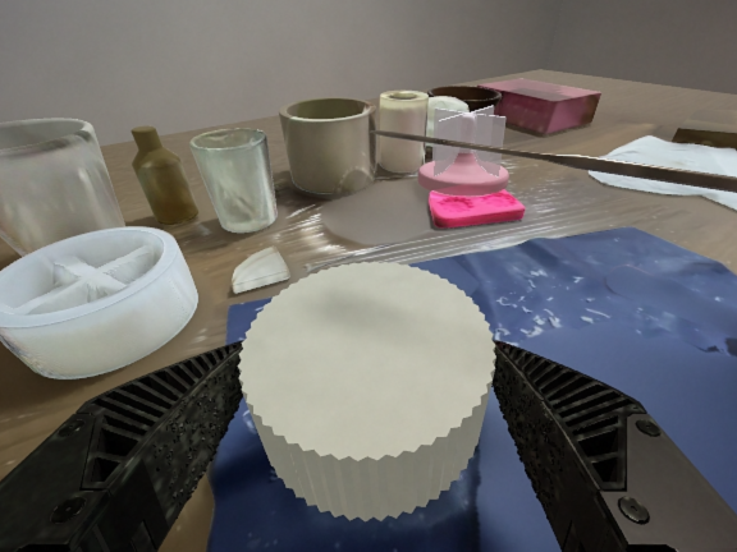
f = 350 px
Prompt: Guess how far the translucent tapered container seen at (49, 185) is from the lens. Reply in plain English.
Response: In this image, the depth of the translucent tapered container seen at (49, 185) is roughly 23 cm.

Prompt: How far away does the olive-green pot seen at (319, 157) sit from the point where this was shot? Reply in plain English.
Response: The distance between the lens and the olive-green pot seen at (319, 157) is 34 cm.

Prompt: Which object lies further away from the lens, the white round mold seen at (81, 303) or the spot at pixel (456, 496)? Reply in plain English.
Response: In this photo, of the white round mold seen at (81, 303) and the spot at pixel (456, 496), the more distant one is the white round mold seen at (81, 303).

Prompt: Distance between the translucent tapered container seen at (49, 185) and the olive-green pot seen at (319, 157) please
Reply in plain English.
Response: Measured in 3D, the distance from the translucent tapered container seen at (49, 185) to the olive-green pot seen at (319, 157) is 19 cm.

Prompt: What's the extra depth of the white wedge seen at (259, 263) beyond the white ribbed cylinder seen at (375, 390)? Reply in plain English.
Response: The distance from the camera to the white wedge seen at (259, 263) exceeds that to the white ribbed cylinder seen at (375, 390) by 15 cm.

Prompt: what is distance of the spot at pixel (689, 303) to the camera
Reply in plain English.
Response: From the lens, the spot at pixel (689, 303) is about 21 cm away.

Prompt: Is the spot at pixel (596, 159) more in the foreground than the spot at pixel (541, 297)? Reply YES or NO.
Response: YES.

